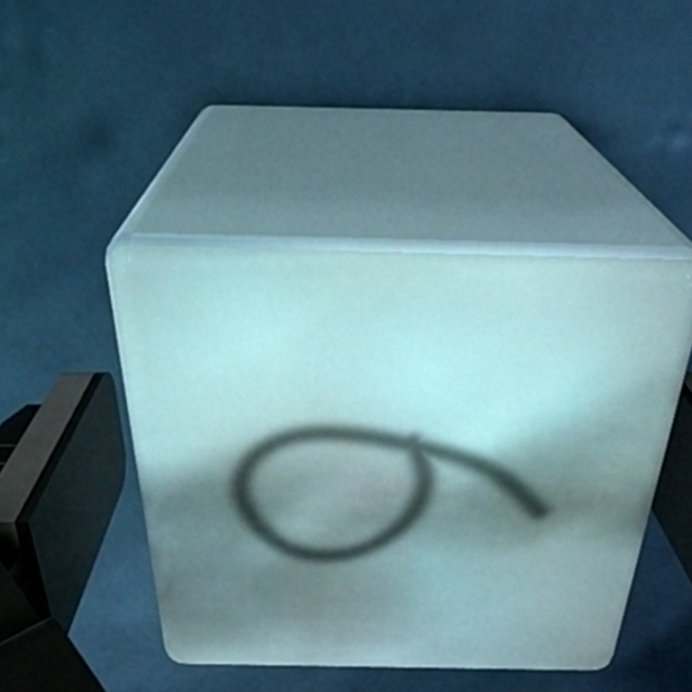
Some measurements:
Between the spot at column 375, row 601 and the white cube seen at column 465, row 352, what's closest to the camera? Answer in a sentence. The white cube seen at column 465, row 352 is the nearer one.
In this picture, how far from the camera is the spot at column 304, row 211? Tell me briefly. Depth: 9.6 centimetres.
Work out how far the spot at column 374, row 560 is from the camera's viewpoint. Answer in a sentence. It's 11.0 centimetres away.
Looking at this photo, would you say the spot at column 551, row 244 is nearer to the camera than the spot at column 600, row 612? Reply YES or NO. YES
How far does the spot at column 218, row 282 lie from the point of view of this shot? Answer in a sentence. I'd say 8.9 centimetres.
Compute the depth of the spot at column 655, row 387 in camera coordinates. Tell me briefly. Looks like 9.6 centimetres.
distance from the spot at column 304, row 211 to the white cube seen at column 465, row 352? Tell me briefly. approx 2.6 centimetres
